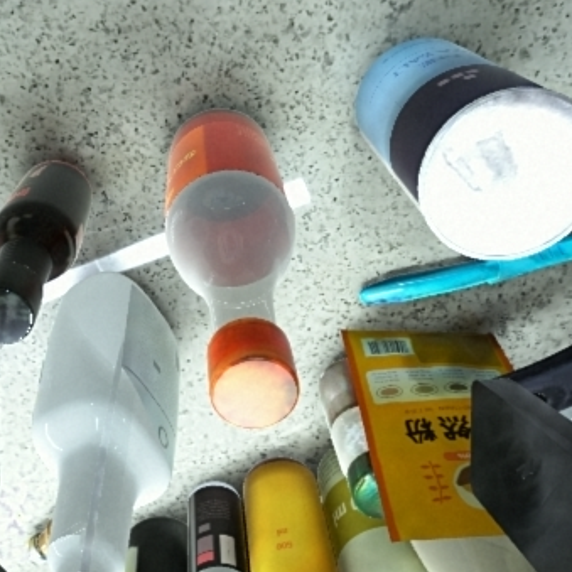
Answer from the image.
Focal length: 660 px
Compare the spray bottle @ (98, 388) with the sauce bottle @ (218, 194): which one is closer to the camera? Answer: the sauce bottle
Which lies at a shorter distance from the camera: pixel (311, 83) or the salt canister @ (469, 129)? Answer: the salt canister @ (469, 129)
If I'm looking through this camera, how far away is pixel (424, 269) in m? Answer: 0.50 meters
